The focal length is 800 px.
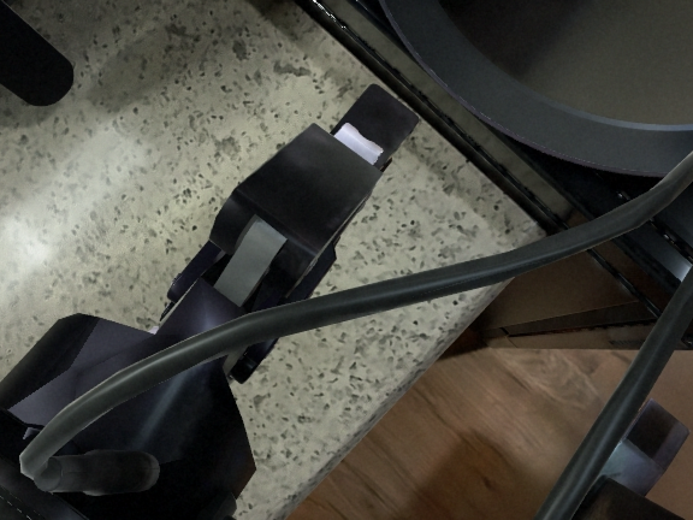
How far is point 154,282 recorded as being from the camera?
45.5 cm

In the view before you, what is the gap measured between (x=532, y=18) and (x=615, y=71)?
1.85 inches

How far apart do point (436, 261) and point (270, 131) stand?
0.121 m

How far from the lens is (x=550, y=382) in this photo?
1.287m

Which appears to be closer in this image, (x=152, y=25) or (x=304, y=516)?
(x=152, y=25)

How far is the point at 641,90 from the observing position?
0.379 m

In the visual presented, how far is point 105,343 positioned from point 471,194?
0.280 meters

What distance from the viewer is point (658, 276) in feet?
1.251

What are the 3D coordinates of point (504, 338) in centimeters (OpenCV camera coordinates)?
(20.5, 10.2, 104.2)

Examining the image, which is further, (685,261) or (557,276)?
(557,276)

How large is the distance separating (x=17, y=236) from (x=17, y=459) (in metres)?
0.293

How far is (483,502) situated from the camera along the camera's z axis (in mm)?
1273

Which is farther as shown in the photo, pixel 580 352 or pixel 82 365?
pixel 580 352

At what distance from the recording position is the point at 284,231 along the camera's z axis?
199mm

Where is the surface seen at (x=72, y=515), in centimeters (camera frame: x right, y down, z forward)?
(-6.5, 6.0, 18.9)

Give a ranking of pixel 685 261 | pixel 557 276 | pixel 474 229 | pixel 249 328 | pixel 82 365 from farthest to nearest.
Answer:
1. pixel 557 276
2. pixel 474 229
3. pixel 685 261
4. pixel 82 365
5. pixel 249 328

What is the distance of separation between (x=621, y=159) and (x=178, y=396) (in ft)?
0.834

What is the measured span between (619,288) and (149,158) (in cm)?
27.5

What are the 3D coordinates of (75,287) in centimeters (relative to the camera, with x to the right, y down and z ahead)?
(-15.5, 1.5, 45.8)

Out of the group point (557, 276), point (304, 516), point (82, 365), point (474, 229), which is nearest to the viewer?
point (82, 365)

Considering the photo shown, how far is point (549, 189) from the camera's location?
0.398 meters

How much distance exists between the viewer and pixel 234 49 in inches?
18.40

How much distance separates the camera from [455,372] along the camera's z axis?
1.296 m
